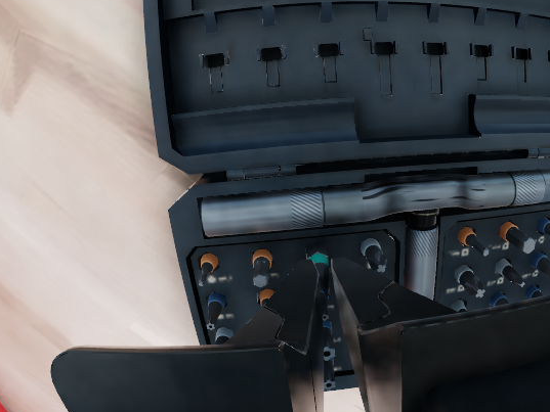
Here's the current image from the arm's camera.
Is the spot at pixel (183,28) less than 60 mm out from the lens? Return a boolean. False
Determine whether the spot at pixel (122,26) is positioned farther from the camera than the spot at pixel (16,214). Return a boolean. False
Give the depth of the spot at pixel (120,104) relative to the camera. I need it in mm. The depth is 123 mm.
